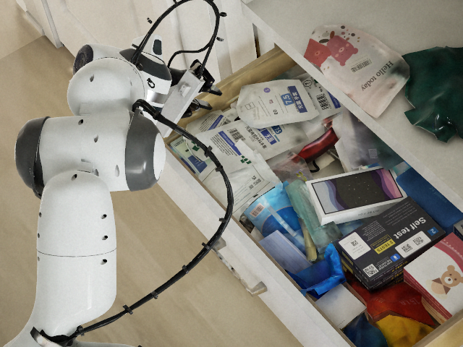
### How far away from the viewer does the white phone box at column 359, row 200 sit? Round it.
2.1 meters

